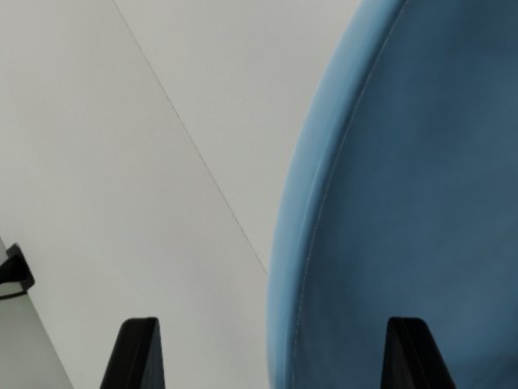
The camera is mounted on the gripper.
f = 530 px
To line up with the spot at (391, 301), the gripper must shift right.
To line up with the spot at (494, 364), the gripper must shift right.
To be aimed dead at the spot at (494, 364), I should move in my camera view down.
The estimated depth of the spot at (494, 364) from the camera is 193 mm.
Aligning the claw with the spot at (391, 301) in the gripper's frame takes 34 mm right and 16 mm down.
